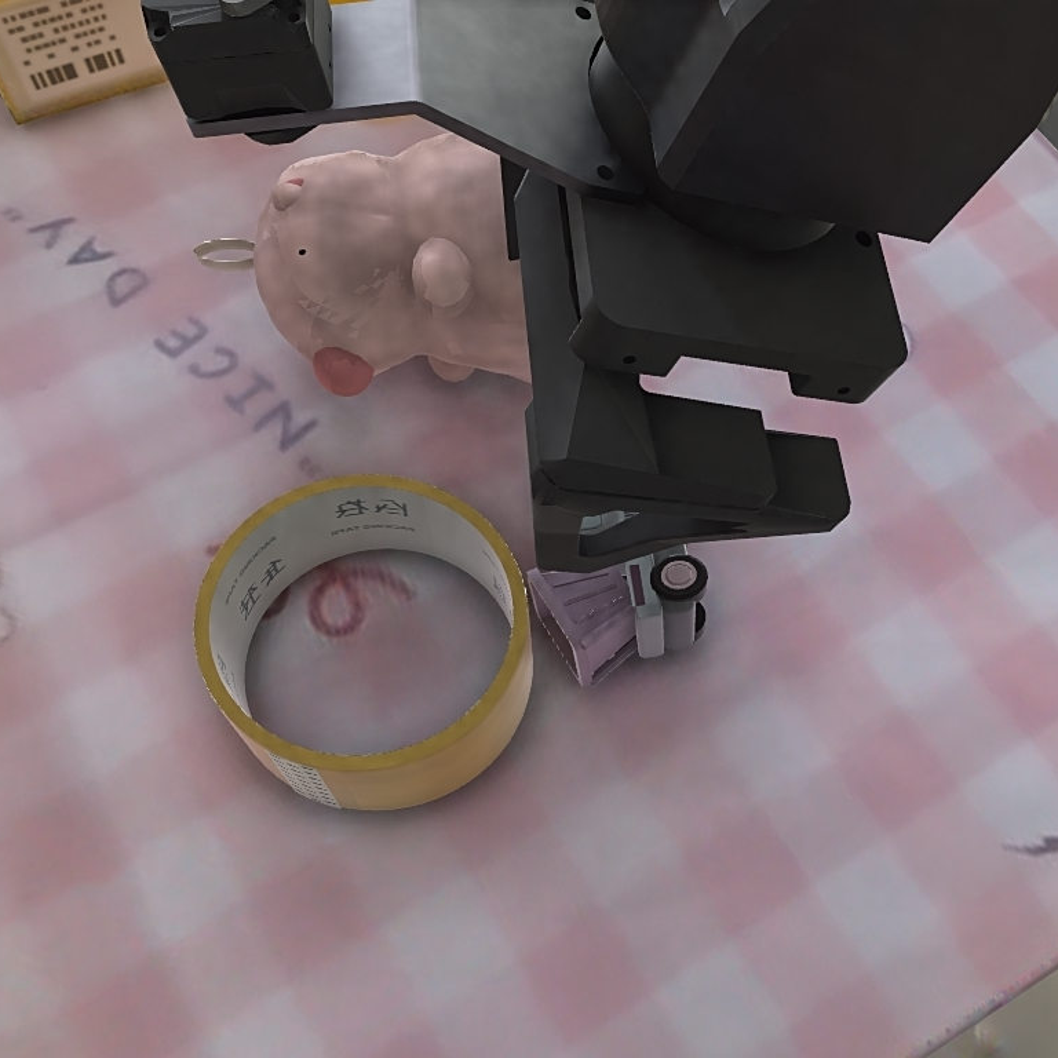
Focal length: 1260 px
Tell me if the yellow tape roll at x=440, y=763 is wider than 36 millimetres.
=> yes
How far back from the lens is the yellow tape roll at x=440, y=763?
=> roughly 322 millimetres
